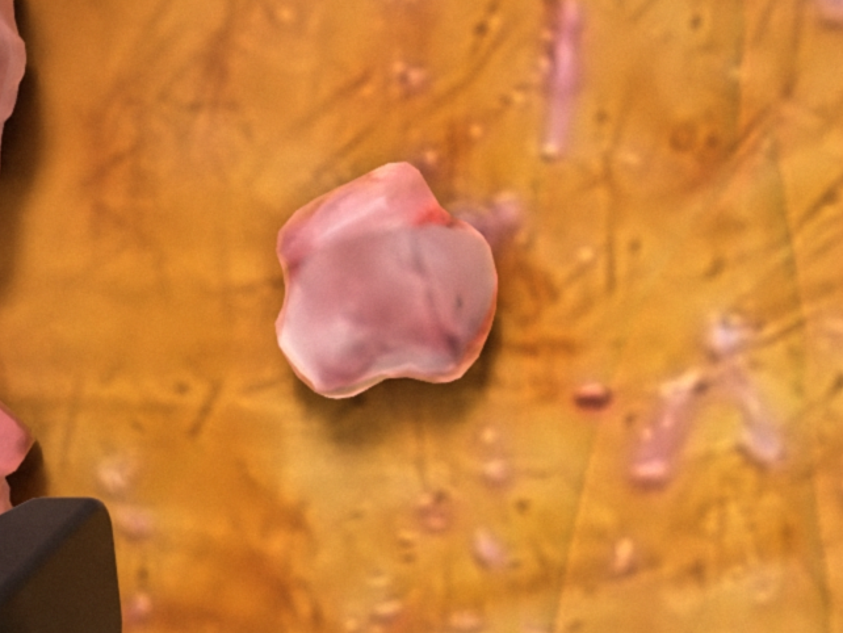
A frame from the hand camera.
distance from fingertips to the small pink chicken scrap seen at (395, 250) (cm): 9.6
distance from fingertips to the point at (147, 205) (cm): 13.0
